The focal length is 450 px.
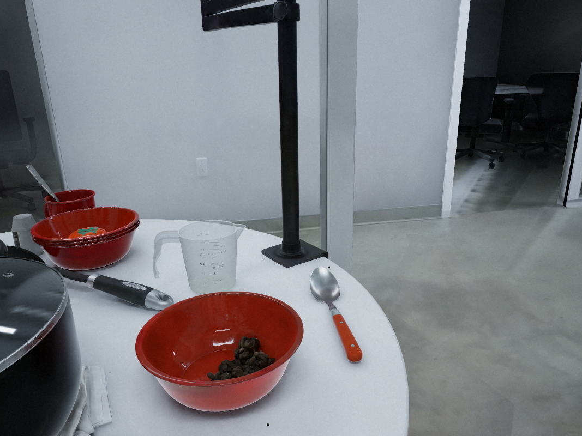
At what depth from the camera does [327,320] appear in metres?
0.567

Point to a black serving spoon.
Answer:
(141, 294)

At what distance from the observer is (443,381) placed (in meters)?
1.535

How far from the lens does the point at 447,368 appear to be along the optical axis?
1599 millimetres

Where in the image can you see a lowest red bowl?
[107, 252]

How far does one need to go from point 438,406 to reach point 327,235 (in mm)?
736

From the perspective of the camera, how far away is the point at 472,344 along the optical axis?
172.9 cm

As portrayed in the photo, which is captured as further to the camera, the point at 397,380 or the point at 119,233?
the point at 119,233

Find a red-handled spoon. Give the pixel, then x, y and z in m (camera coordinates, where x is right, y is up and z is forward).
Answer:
[329,288], at (0.053, -0.099, 0.633)

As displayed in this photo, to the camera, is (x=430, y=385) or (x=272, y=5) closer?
(x=272, y=5)

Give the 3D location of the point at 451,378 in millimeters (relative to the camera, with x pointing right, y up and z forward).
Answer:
(550, -550, 1550)

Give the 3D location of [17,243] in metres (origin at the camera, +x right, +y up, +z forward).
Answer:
(-0.462, -0.043, 0.765)

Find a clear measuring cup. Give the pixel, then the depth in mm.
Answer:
(210,261), 613 mm

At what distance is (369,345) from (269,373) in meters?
0.159

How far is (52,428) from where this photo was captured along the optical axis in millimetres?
349

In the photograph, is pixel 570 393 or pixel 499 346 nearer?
pixel 570 393

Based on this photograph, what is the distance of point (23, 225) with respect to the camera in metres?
0.759

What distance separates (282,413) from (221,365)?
0.080 meters

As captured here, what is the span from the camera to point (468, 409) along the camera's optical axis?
141.3 centimetres

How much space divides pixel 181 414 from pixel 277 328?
0.424ft

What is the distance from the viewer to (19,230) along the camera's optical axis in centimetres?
75.8
